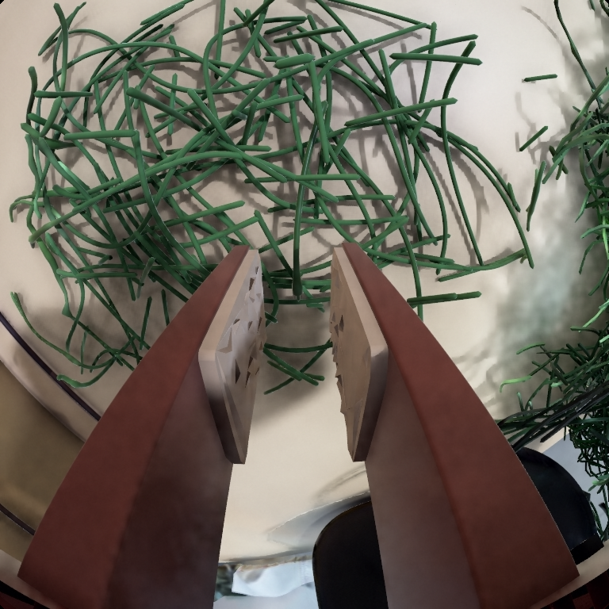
What is point (277,227)'s position relative to the fingertips, in the tool frame? Report lengths in inches. Just the number. Use signs: + is right and up and forward.

[-0.3, 0.3, 1.6]

What is point (445,216)'s position relative to the fingertips, in the tool frame? Report lengths in inches. Just the number. Positive means right and up and forward.

[2.0, 0.6, 1.1]

What is point (325,404)'s position relative to the fingertips, in the tool frame? Report lengths in inches. Just the number. Positive means right and up and forward.

[0.5, -3.3, 1.6]

